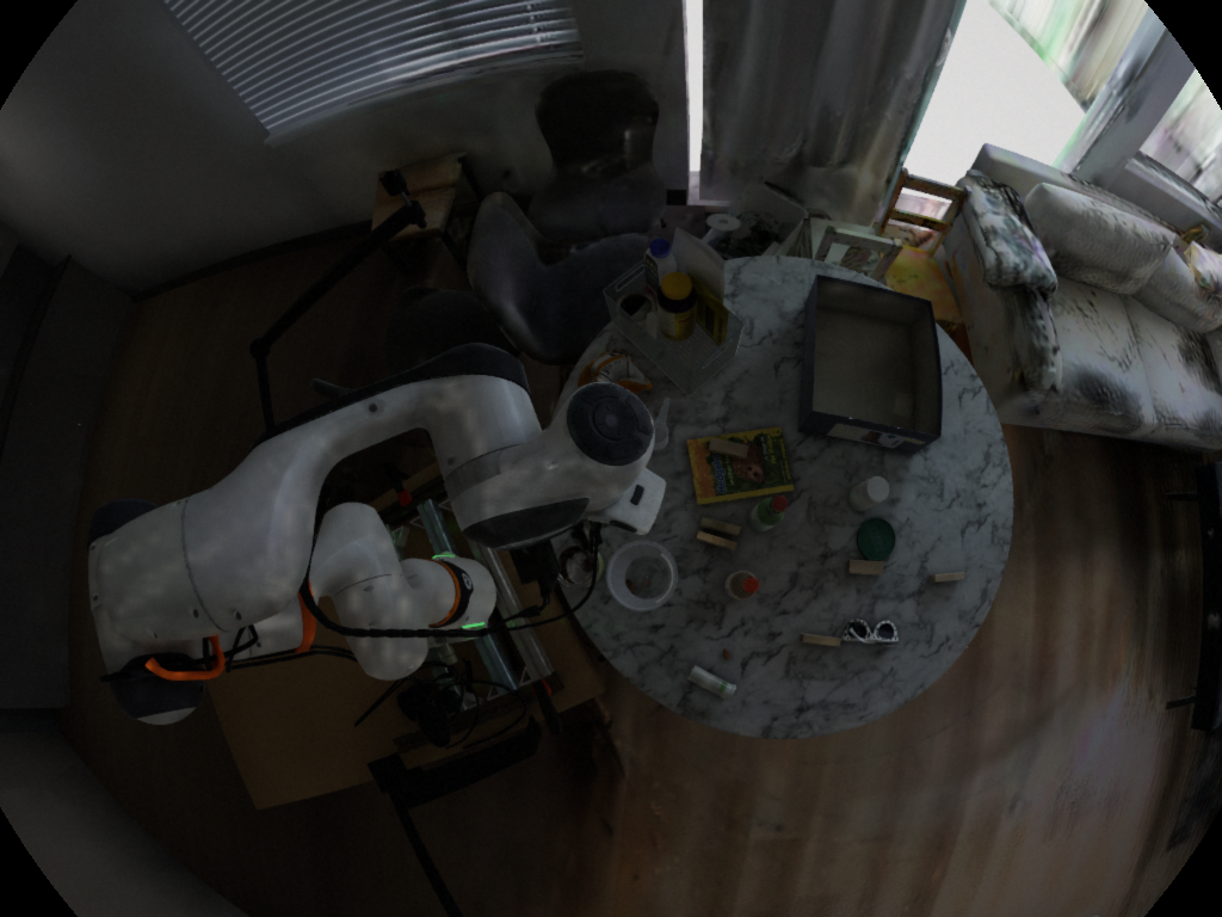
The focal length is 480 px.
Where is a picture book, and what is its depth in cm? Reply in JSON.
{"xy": [720, 481], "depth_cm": 90.9}
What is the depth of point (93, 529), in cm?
25.8
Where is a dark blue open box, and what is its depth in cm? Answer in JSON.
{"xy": [898, 355], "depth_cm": 93.0}
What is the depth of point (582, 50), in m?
1.267
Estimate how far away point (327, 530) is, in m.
0.556
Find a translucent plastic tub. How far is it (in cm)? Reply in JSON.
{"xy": [639, 564], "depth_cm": 89.8}
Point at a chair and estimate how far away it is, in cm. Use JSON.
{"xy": [608, 139], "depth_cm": 149.1}
